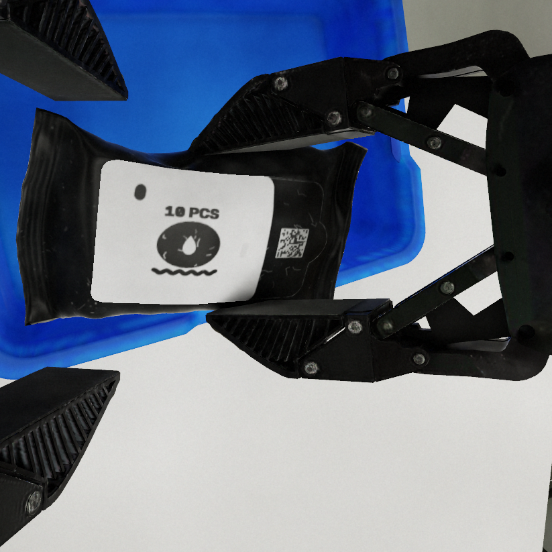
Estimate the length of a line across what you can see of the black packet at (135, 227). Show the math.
True size ≈ 12.9 cm
Edges: (18, 215), (344, 250)
Size in pixels = √((344 - 18)² + (250 - 215)²) = 328 px
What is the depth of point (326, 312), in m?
0.185
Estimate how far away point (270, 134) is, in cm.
18.7
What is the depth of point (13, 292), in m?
0.342
